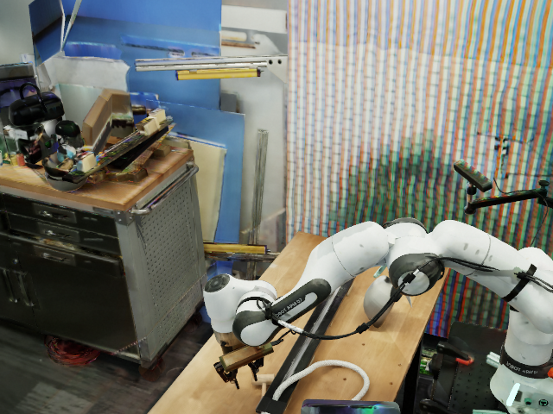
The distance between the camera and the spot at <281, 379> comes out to 1.8 m.
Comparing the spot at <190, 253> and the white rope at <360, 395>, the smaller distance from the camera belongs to the white rope at <360, 395>.
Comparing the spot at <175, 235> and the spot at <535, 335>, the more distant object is the spot at <175, 235>.
